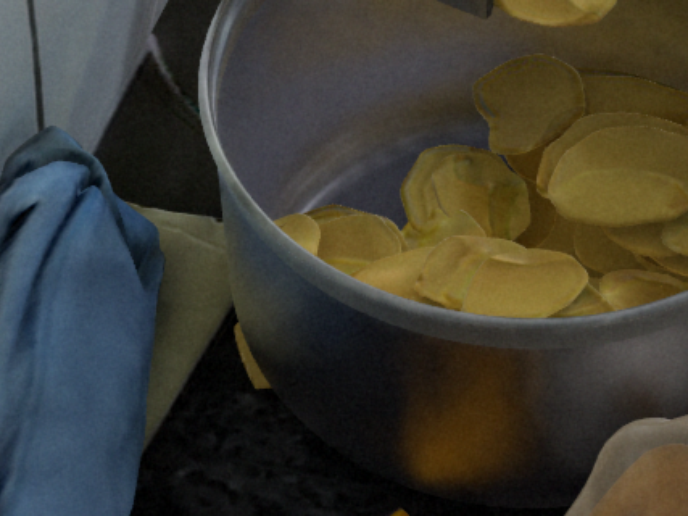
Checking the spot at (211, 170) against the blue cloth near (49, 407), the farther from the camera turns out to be the spot at (211, 170).
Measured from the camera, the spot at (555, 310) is 113.2 cm away.
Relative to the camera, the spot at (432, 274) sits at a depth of 114.5 cm.
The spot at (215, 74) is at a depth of 113.7 cm.
